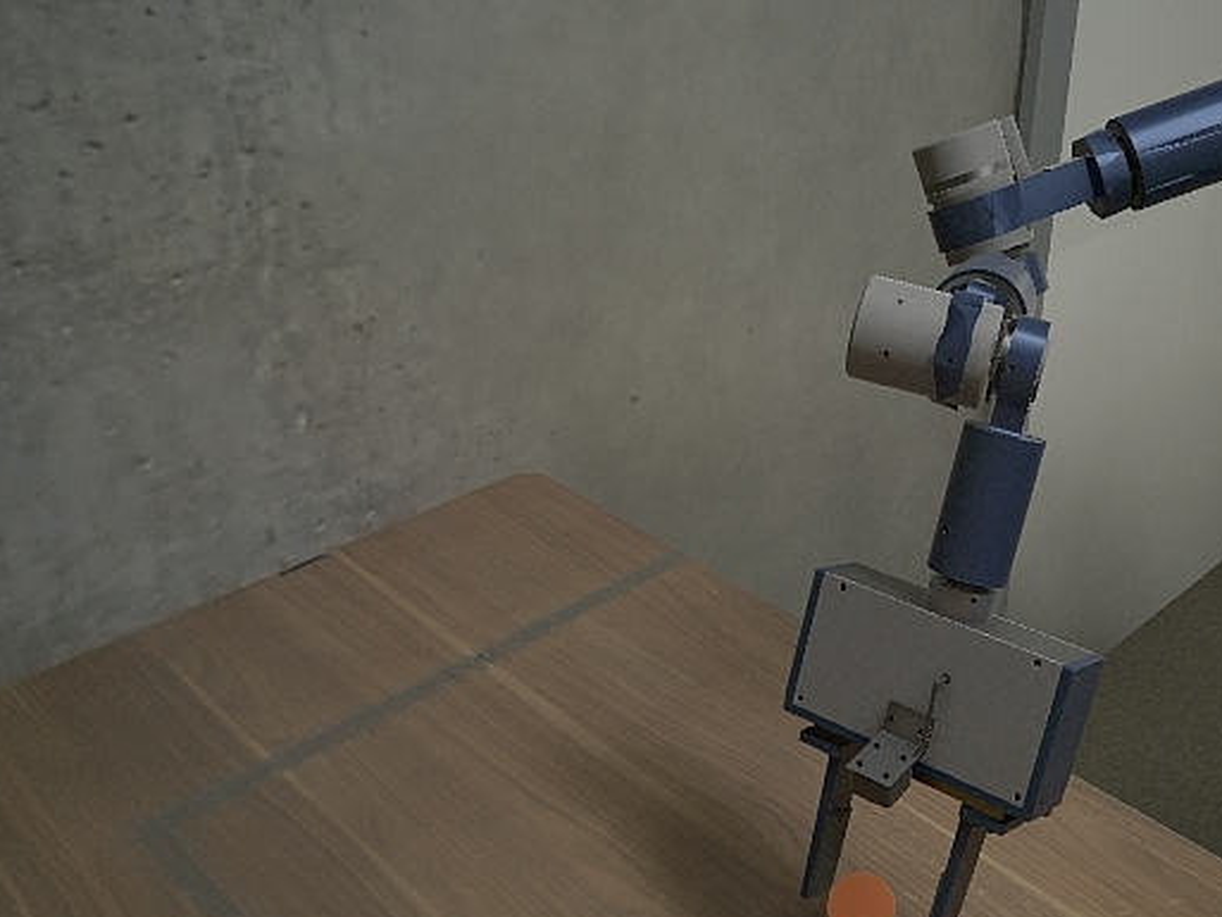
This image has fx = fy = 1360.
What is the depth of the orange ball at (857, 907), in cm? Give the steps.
Physical span ≈ 4.2 cm
Opposite edges: (826, 907), (895, 907)
Apparent span = 895 − 826 = 69 px
Distance from the camera = focal length × physical span ÷ apparent span = 1360 × 4.2 ÷ 69 = 82.8 cm
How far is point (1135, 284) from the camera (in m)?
2.099
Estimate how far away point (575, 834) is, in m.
0.910
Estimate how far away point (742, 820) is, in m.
0.926
